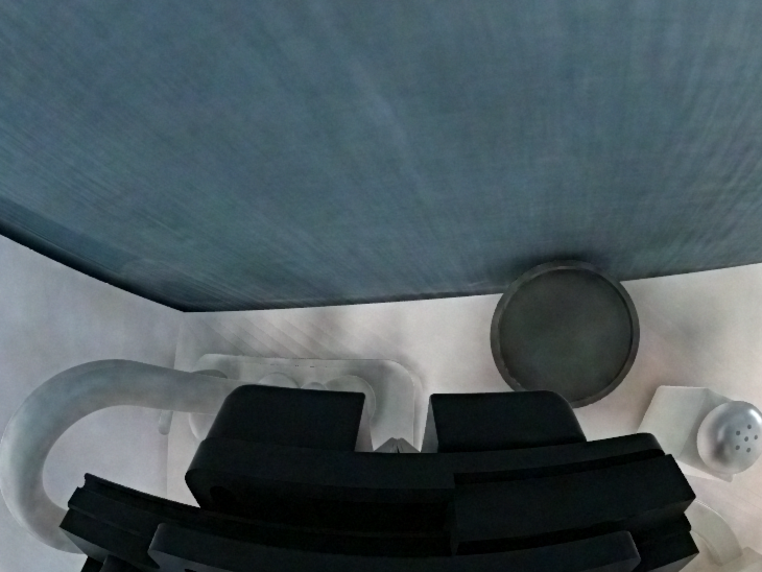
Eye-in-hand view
| fingertip move to the can at (x=548, y=309) | Right: 2.5 in; up: 1.9 in; forward: 1.1 in |
| TCP correction for the spot at (x=496, y=340) | Right: 1.7 in; up: 1.4 in |
| forward fingertip travel left to the spot at (x=558, y=356) | 0.5 in |
| forward distance from the fingertips along the tool axis to the spot at (x=496, y=340) | 0.9 in |
| the spot at (x=439, y=260) lateral position vs fingertips | Right: 0.8 in |
